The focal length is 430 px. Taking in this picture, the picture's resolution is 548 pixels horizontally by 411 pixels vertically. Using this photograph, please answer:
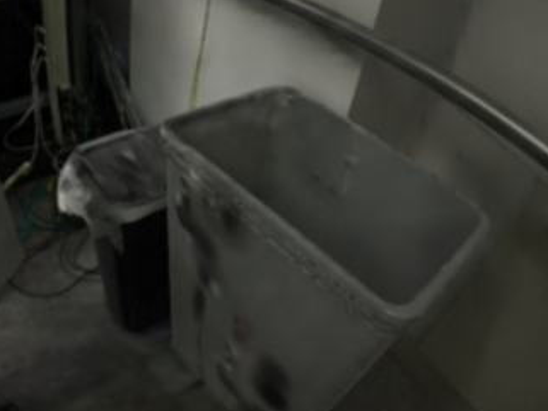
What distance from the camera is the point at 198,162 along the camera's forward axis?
25.97 inches

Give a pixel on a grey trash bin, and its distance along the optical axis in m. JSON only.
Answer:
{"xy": [258, 178], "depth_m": 1.026}

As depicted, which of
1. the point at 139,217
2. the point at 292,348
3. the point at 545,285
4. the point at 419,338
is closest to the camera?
the point at 292,348

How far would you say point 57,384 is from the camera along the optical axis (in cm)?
98.7

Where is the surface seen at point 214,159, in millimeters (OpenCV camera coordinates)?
(-120, -93, 867)

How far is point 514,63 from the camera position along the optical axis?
0.845 meters

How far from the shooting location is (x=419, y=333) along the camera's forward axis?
4.337 feet

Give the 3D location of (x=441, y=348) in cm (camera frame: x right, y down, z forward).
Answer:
(52.5, 43.4, 122.9)

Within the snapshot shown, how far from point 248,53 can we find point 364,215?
495mm

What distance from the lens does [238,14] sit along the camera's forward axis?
3.341 ft

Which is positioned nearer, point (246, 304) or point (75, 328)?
point (246, 304)

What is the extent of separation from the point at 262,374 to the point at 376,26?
70.3 cm

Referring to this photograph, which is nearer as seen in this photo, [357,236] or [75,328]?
[357,236]

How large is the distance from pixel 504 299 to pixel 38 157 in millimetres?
1798

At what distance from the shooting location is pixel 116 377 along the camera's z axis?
104.8 cm

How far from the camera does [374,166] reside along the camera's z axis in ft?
2.713

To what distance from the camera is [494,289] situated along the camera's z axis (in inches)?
40.64

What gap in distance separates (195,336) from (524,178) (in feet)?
2.862
